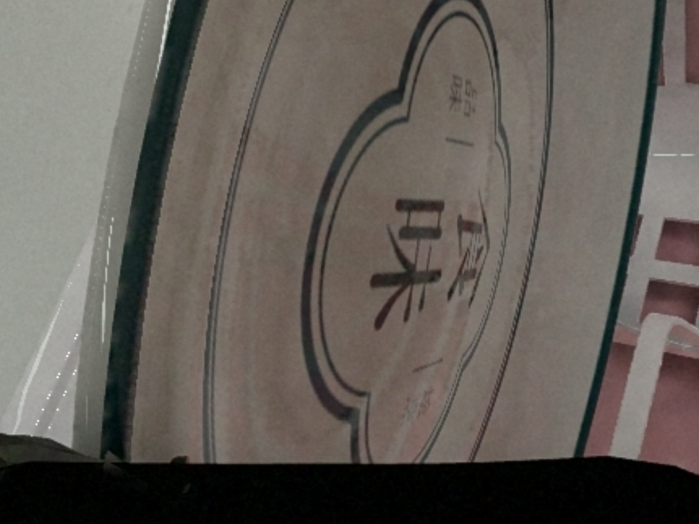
sensor-to-pixel (677, 461) distance	23.7 centimeters
estimated depth of pixel (599, 279)	20.2 centimeters
viewer distance to pixel (205, 425)	8.0 centimeters
pixel (636, 180) distance from viewpoint	20.0 centimeters
